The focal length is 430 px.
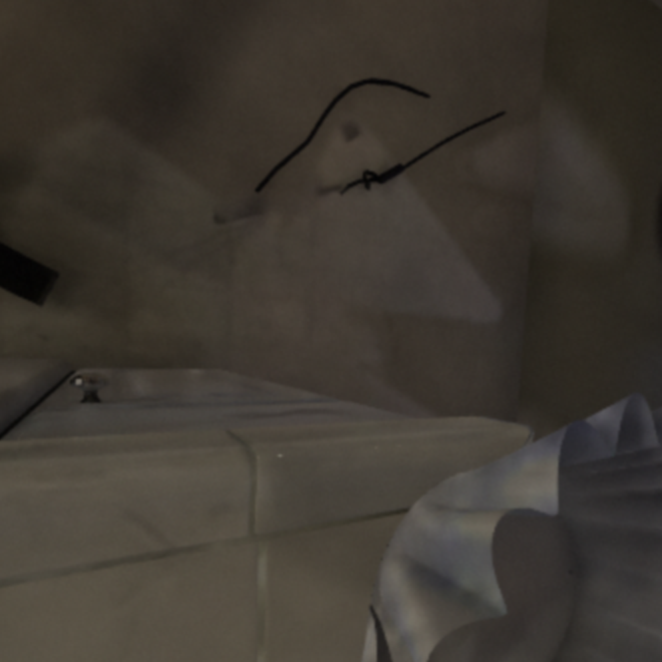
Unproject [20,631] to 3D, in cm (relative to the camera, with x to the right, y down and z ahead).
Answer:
(-11.4, 11.3, 14.8)

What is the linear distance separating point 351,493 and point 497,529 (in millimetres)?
99

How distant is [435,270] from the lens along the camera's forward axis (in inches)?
55.32

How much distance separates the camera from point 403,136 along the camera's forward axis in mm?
1364

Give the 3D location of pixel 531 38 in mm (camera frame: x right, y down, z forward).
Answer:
(697, -954, 1615)

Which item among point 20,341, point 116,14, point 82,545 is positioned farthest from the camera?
point 116,14

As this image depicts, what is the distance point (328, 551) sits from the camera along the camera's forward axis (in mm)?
204

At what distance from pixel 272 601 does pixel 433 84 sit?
152.8cm

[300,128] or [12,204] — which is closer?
[12,204]

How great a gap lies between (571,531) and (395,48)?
1.487 m

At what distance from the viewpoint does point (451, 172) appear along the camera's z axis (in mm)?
1443

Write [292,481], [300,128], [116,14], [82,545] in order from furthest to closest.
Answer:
[300,128]
[116,14]
[292,481]
[82,545]

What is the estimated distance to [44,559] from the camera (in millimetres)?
153

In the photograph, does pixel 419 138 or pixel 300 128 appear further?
pixel 419 138

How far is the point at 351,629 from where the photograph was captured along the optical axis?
0.207 meters

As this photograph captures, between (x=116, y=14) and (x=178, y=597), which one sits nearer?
(x=178, y=597)

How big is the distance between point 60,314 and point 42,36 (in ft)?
1.760

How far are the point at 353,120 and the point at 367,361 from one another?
0.665 metres

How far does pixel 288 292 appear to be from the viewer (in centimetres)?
118.1

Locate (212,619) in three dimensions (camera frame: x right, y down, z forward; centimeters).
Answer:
(-5.2, 13.2, 17.7)

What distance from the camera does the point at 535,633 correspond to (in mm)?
125

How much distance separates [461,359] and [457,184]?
564 mm

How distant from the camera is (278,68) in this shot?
119.9 cm
